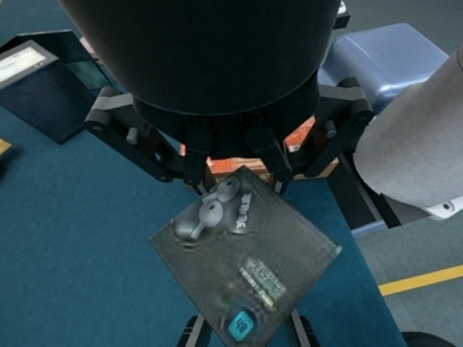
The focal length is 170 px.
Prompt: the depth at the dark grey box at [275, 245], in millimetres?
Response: about 129 millimetres

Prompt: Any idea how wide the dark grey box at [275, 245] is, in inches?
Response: about 4.3 inches

